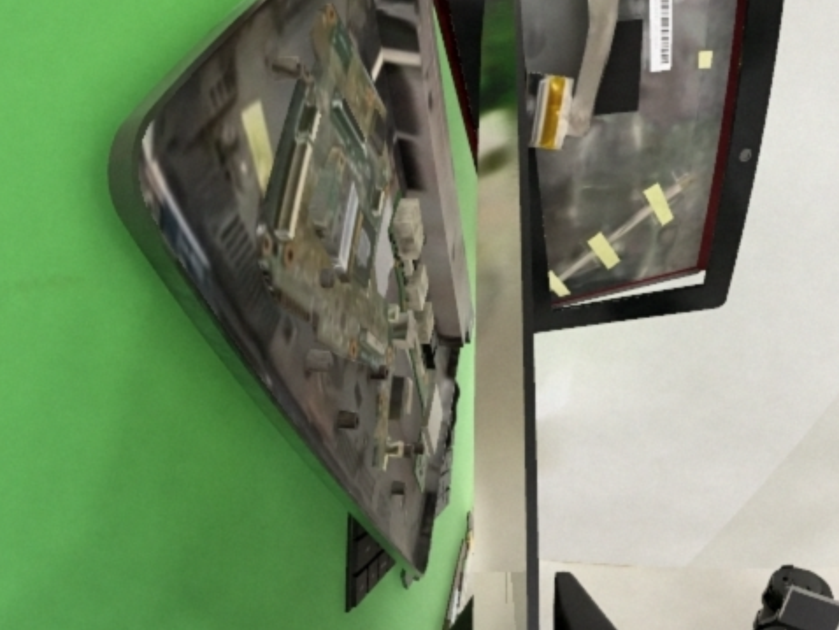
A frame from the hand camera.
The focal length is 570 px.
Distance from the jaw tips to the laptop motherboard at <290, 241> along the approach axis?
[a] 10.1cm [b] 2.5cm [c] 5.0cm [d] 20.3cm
c
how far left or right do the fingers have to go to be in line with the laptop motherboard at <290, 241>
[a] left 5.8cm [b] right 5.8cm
a
